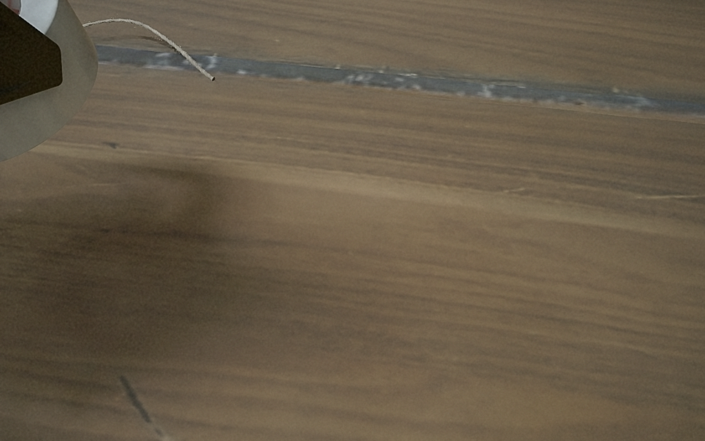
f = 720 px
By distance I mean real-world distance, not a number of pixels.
Prompt: The spot at pixel (228, 169) to the spot at pixel (543, 384), how far?
Response: ~16.3cm.

Prompt: Is the gap between the camera and the spot at pixel (121, 280) smaller than 40cm?
Response: Yes.

Prompt: At what distance from the camera does the spot at pixel (543, 384) appear?
Response: ~23.9cm.

Prompt: Depth estimate for the spot at pixel (424, 324), please.
Response: ~25.7cm.

Prompt: How long would a straight line from the spot at pixel (121, 280) to the spot at pixel (56, 340) be?
Response: ~3.2cm.

Prompt: Say the depth of the spot at pixel (56, 340).
Response: ~25.5cm.

Prompt: Give me the direct distance from the spot at pixel (284, 19) to the spot at pixel (407, 211).
Response: ~16.7cm.

Prompt: Please determine whether the spot at pixel (228, 169) is closer to the camera than the spot at pixel (284, 19).
Response: Yes.

